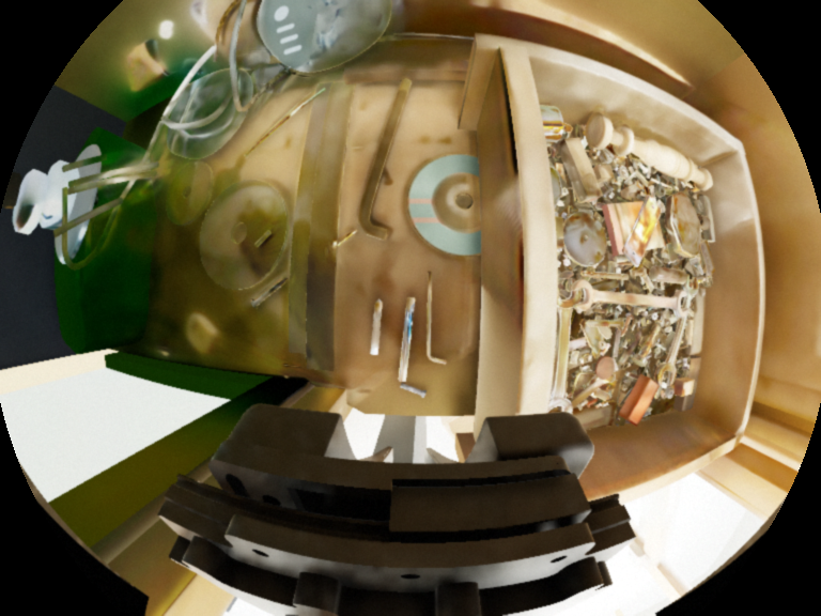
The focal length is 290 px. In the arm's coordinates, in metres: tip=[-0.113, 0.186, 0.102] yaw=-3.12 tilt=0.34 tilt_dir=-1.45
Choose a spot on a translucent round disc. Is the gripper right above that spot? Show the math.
Translucent round disc: pixel (237, 258)
Spot straight below the gripper: (414, 391)
Error right in the picture ~ -0.183 m
Error up in the picture ~ 0.121 m
Picture right, in the arm's axes = (cos(yaw), sin(yaw)) = (cos(-3.12), sin(-3.12)) = (-1.000, -0.022)
Picture up, in the arm's axes = (-sin(yaw), cos(yaw)) = (0.022, -1.000)
Move = error right * picture right + error up * picture up = -0.183 * (-1.000, -0.022) + 0.121 * (0.022, -1.000) = (0.186, -0.117) m
Target = tip + move = (-0.113, 0.186) + (0.186, -0.117) = (0.073, 0.069) m
Length of the move = sqrt(0.186**2 + (-0.117)**2) = 0.220 m
Lined up (within 0.02 m)? 0.220 >= 0.02, so no
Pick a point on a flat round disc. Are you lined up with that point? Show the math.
Flat round disc: pixel (461, 233)
Spot straight below the gripper: (414, 391)
Error right in the picture ~ 0.037 m
Error up in the picture ~ 0.142 m
Picture right, in the arm's axes = (cos(yaw), sin(yaw)) = (cos(-3.12), sin(-3.12)) = (-1.000, -0.022)
Picture up, in the arm's axes = (-sin(yaw), cos(yaw)) = (0.022, -1.000)
Move = error right * picture right + error up * picture up = 0.037 * (-1.000, -0.022) + 0.142 * (0.022, -1.000) = (-0.034, -0.143) m
Target = tip + move = (-0.113, 0.186) + (-0.034, -0.143) = (-0.147, 0.043) m
Length of the move = sqrt((-0.034)**2 + (-0.143)**2) = 0.147 m
Lined up (within 0.02 m)? 0.147 >= 0.02, so no
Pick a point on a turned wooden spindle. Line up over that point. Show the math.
Turned wooden spindle: pixel (675, 167)
Spot straight below the gripper: (414, 391)
Error right in the picture ~ 0.239 m
Error up in the picture ~ 0.217 m
Picture right, in the arm's axes = (cos(yaw), sin(yaw)) = (cos(-3.12), sin(-3.12)) = (-1.000, -0.022)
Picture up, in the arm's axes = (-sin(yaw), cos(yaw)) = (0.022, -1.000)
Move = error right * picture right + error up * picture up = 0.239 * (-1.000, -0.022) + 0.217 * (0.022, -1.000) = (-0.234, -0.222) m
Target = tip + move = (-0.113, 0.186) + (-0.234, -0.222) = (-0.347, -0.036) m
Length of the move = sqrt((-0.234)**2 + (-0.222)**2) = 0.323 m
Lined up before moving (within 0.02 m)? 0.323 >= 0.02, so no
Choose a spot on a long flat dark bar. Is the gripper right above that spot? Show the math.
Long flat dark bar: pixel (328, 162)
Spot straight below the gripper: (414, 391)
Error right in the picture ~ -0.089 m
Error up in the picture ~ 0.215 m
Picture right, in the arm's axes = (cos(yaw), sin(yaw)) = (cos(-3.12), sin(-3.12)) = (-1.000, -0.022)
Picture up, in the arm's axes = (-sin(yaw), cos(yaw)) = (0.022, -1.000)
Move = error right * picture right + error up * picture up = -0.089 * (-1.000, -0.022) + 0.215 * (0.022, -1.000) = (0.094, -0.213) m
Target = tip + move = (-0.113, 0.186) + (0.094, -0.213) = (-0.019, -0.027) m
Length of the move = sqrt(0.094**2 + (-0.213)**2) = 0.233 m
Lined up (within 0.02 m)? 0.233 >= 0.02, so no
